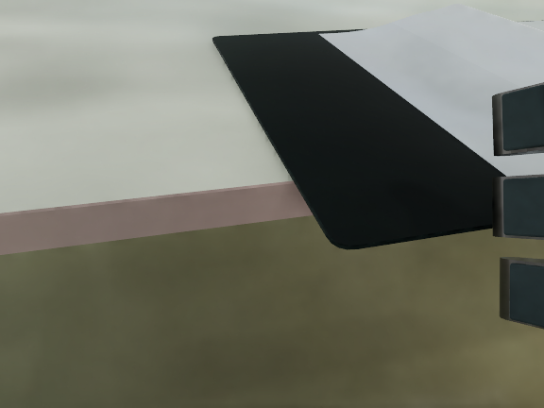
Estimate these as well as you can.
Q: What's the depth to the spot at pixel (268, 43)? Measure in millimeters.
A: 399 mm
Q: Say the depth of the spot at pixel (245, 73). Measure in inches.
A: 13.0 in
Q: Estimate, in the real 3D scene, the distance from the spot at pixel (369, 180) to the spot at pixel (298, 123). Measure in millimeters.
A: 72 mm
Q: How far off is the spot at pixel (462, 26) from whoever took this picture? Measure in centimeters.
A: 40.8 cm
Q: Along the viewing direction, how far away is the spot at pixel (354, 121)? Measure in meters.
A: 0.268 m
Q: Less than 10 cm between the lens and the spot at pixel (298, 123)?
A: No
